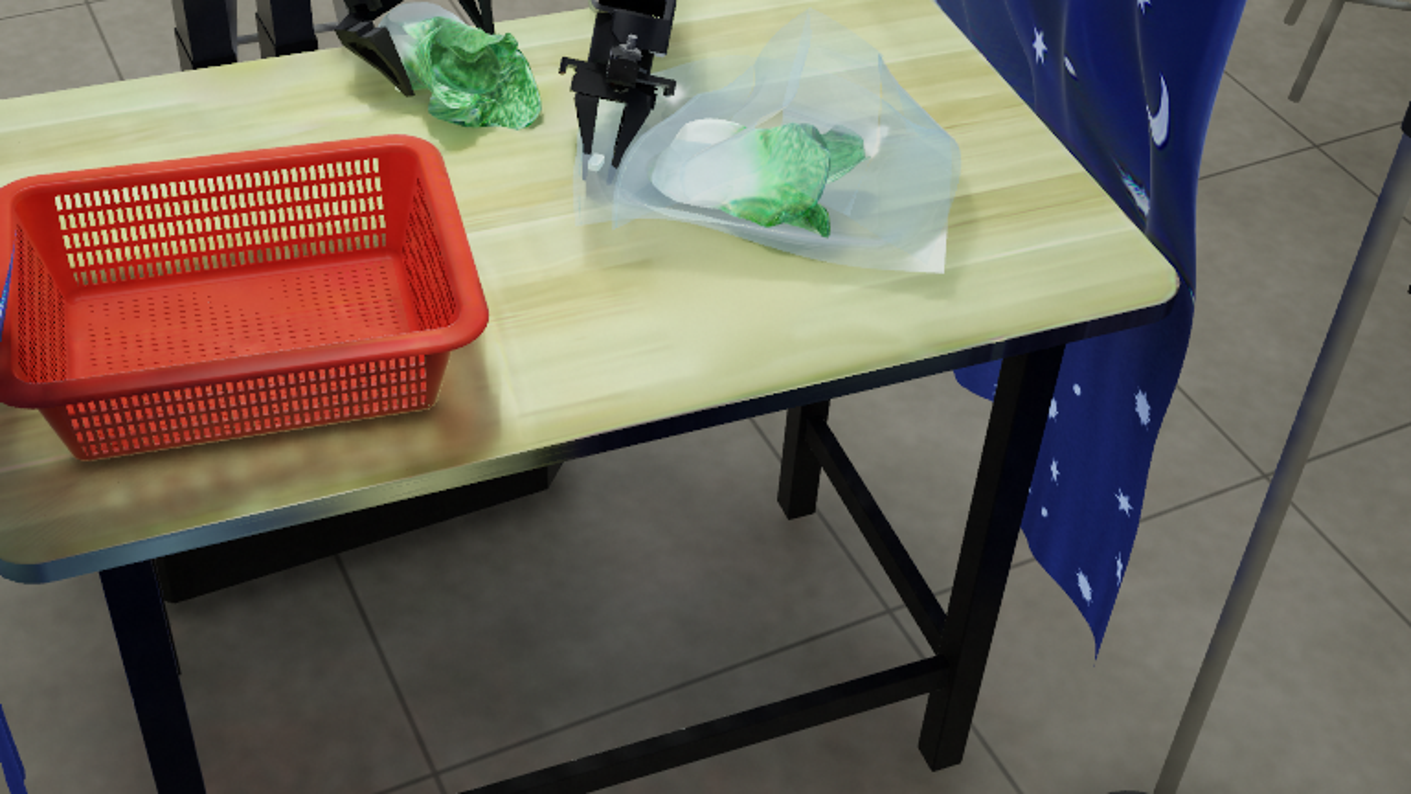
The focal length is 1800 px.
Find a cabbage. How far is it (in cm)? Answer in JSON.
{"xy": [485, 90], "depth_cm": 166.7}
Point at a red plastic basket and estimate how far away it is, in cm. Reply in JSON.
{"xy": [212, 379], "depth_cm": 126.5}
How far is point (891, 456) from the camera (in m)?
2.456
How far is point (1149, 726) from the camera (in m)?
2.142
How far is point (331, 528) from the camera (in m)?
2.189
